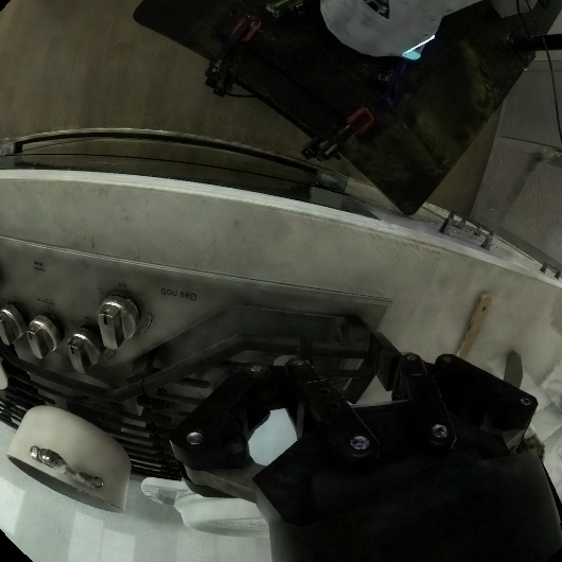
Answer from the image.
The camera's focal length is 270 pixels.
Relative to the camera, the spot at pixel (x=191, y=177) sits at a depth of 28.6 centimetres.
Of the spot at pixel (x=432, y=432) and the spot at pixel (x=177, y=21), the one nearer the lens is the spot at pixel (x=432, y=432).
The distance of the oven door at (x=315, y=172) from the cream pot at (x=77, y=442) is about 54.0 centimetres.
